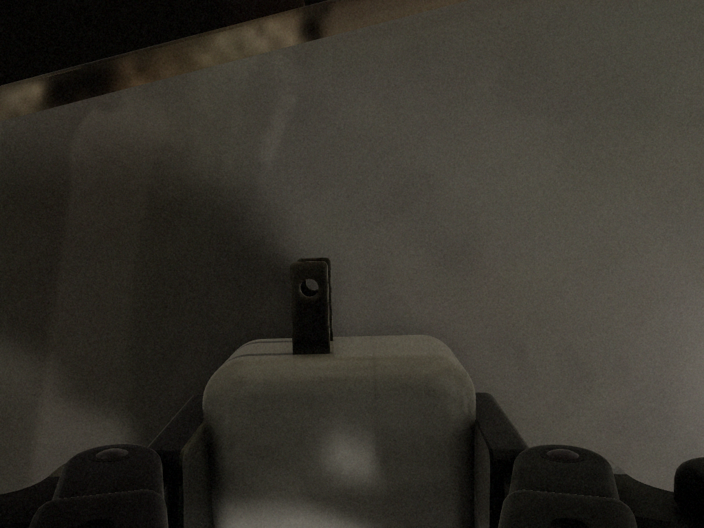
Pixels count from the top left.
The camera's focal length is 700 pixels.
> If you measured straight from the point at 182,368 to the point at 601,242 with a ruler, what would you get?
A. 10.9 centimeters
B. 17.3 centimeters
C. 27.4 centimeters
A
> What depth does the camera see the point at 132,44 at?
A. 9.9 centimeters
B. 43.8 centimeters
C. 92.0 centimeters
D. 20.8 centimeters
C
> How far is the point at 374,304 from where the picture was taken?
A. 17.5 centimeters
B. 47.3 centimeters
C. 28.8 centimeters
A
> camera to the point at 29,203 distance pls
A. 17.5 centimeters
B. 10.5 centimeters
A
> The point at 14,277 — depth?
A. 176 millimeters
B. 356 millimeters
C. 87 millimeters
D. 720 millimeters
A
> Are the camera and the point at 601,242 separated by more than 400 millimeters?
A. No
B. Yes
A
